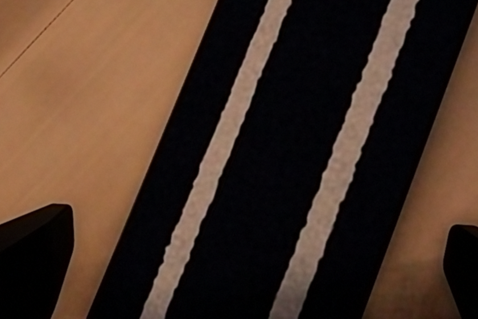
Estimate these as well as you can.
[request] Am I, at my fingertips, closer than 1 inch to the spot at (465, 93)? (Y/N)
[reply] N.
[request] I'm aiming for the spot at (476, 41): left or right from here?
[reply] right
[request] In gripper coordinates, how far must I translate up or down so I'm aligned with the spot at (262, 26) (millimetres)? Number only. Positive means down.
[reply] -42
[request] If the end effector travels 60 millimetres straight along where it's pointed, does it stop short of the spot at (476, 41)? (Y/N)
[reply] N.
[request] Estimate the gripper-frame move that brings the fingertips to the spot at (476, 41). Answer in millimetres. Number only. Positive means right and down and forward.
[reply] 56, -36, 40
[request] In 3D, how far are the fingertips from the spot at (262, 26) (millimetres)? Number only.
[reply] 45
